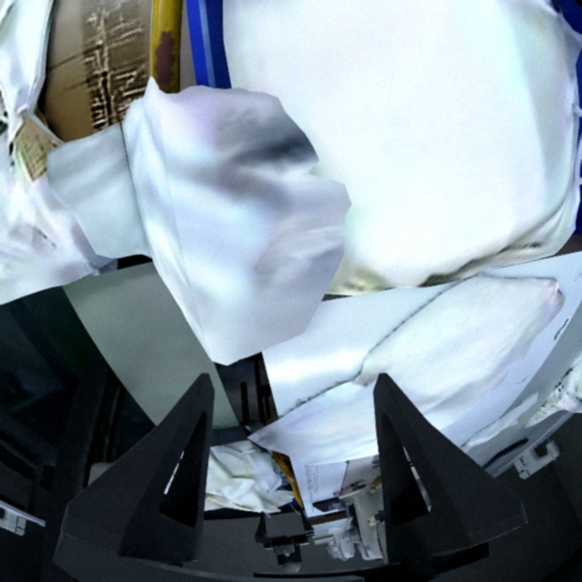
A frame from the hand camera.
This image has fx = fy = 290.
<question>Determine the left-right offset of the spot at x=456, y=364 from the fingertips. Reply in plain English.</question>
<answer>Seen from the wrist camera, the spot at x=456, y=364 is offset from the fingertips by 20.7 centimeters to the right.</answer>
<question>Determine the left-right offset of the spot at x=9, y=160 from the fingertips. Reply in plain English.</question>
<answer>Seen from the wrist camera, the spot at x=9, y=160 is offset from the fingertips by 36.7 centimeters to the left.</answer>
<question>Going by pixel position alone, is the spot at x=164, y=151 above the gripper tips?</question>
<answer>Yes.</answer>
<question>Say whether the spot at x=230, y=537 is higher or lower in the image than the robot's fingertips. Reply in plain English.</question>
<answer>In the image, the spot at x=230, y=537 appears lower than the robot's fingertips.</answer>
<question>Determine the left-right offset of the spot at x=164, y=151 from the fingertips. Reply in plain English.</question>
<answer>Seen from the wrist camera, the spot at x=164, y=151 is offset from the fingertips by 8.5 centimeters to the left.</answer>
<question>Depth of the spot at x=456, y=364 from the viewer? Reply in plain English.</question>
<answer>The camera is separated from the spot at x=456, y=364 by 32.1 centimeters.</answer>
